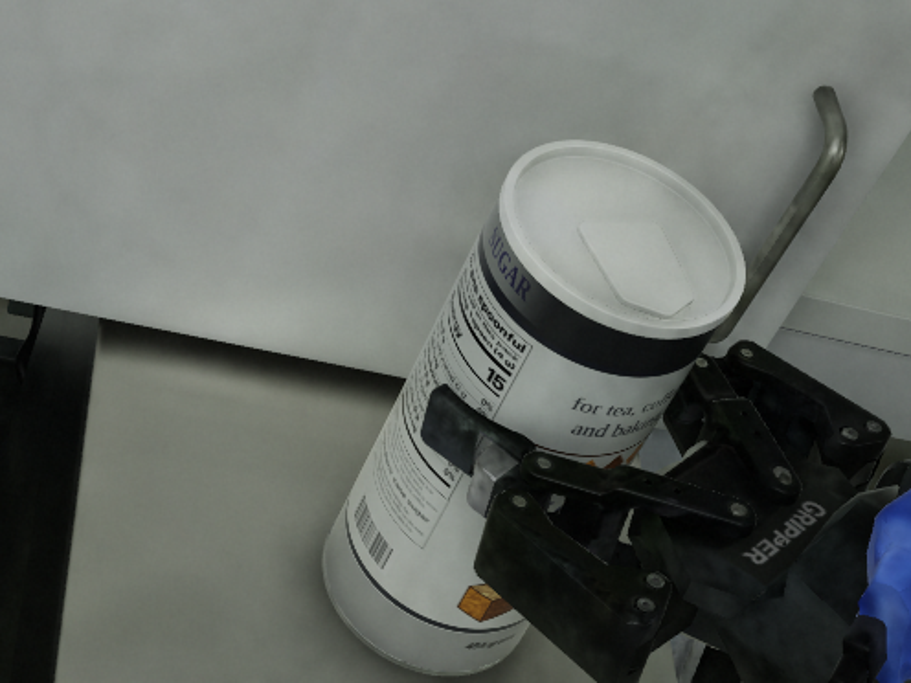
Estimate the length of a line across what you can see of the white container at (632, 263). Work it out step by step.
True size ≈ 19.1 cm
Opposite edges: (407, 668), (660, 163)
Size in pixels = sqrt((660 - 407)^2 + (668 - 163)^2) = 565 px
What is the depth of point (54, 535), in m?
0.67
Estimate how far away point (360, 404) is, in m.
0.71
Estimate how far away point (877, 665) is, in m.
0.41
